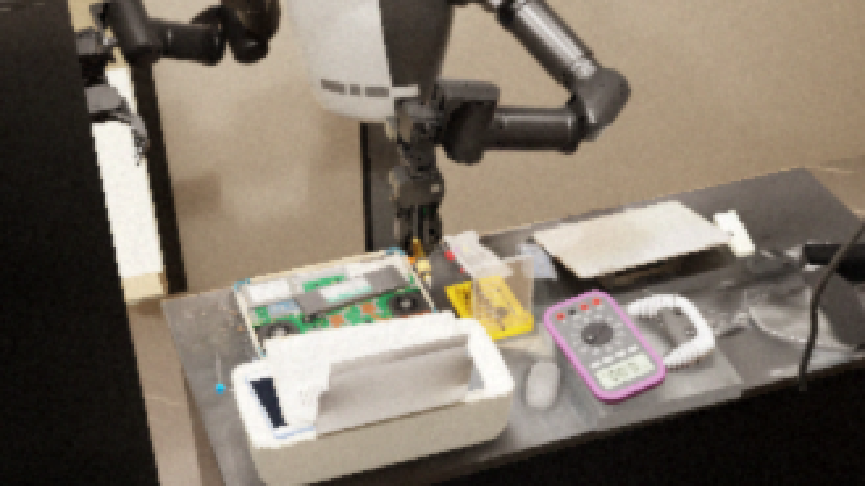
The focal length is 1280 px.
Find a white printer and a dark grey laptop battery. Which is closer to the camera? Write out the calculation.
White printer: pixel (382, 424), depth ≈ 199.2 cm
Dark grey laptop battery: pixel (314, 303), depth ≈ 233.5 cm
Compare the depths: 199.2 < 233.5
Closer to the camera: white printer
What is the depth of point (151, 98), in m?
3.218
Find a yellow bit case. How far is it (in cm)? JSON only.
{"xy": [511, 316], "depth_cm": 232.5}
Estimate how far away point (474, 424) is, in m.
2.071
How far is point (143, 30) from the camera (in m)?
2.392
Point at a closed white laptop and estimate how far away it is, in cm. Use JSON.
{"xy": [679, 237], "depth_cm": 249.1}
